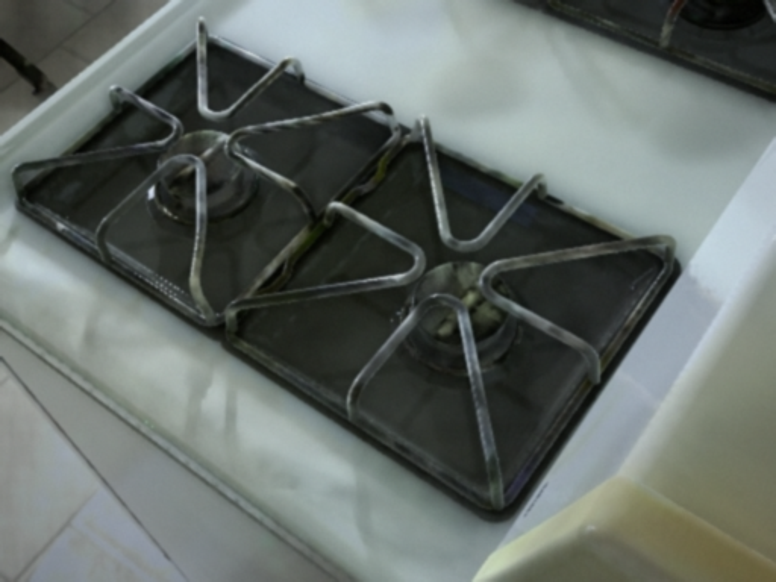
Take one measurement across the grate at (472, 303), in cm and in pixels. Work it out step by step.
Real span: about 21.7 cm
Opposite edges: (326, 207), (596, 384)
Apparent span = sqrt((596 - 326)^2 + (384 - 207)^2) = 323 px
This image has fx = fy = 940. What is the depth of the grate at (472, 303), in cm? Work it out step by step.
Distance from the camera = focal length * real span / apparent span = 940 * 21.7 / 323 = 63.2 cm
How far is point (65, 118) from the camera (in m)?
0.746
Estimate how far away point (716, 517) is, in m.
0.245
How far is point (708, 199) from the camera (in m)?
0.654
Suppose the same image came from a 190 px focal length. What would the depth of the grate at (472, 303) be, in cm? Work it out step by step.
Distance from the camera = focal length * real span / apparent span = 190 * 21.7 / 323 = 12.8 cm
